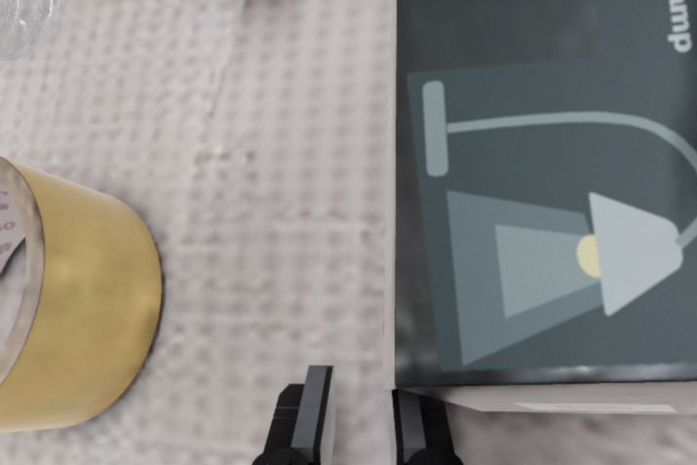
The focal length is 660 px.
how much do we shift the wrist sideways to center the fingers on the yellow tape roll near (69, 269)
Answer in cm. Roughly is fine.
For the yellow tape roll near (69, 269): 9 cm to the left.
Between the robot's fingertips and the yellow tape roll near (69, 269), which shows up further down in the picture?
The robot's fingertips are further down in the picture.
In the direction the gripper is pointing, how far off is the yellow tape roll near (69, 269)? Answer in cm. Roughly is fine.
Still 3 cm.
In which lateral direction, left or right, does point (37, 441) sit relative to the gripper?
From what I can see, left.
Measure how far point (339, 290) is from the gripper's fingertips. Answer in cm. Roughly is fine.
Around 5 cm, I'd say.
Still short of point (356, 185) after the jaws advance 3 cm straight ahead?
Yes
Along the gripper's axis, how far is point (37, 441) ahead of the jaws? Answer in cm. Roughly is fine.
Still 5 cm.
